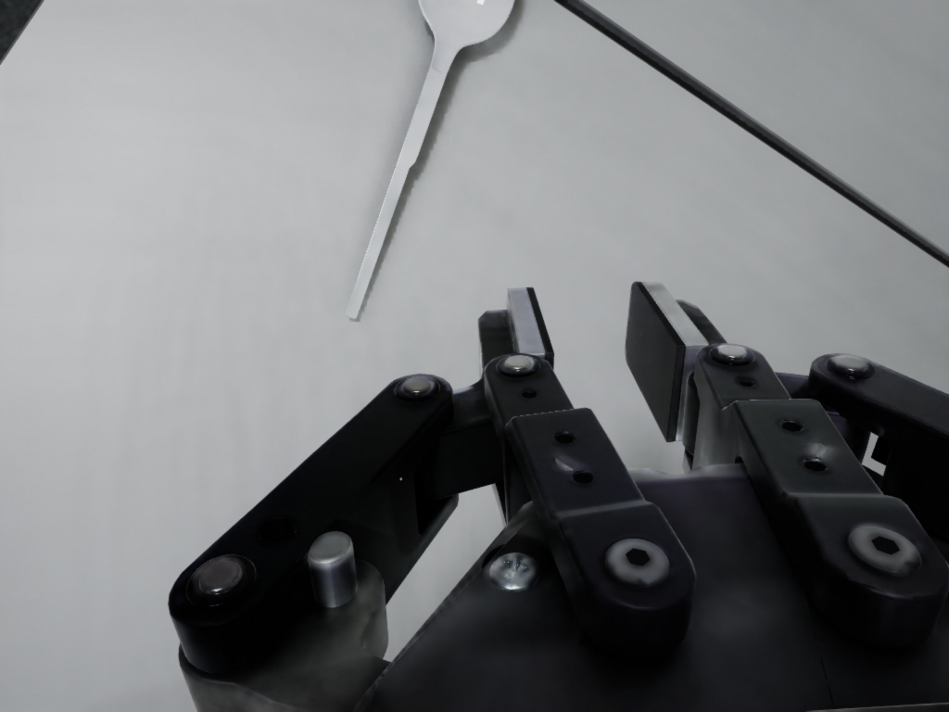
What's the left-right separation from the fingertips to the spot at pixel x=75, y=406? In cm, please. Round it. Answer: left by 15cm
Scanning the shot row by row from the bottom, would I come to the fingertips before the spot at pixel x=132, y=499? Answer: no
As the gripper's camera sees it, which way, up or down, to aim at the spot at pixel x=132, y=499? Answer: down
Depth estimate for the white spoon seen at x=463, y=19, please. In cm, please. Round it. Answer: 27cm
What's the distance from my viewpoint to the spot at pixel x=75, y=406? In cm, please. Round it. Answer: 22cm
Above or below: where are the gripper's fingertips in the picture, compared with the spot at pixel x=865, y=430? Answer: above
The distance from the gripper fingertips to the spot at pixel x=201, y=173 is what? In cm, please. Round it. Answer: 15cm
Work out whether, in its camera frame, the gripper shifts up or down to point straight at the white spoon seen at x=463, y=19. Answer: up
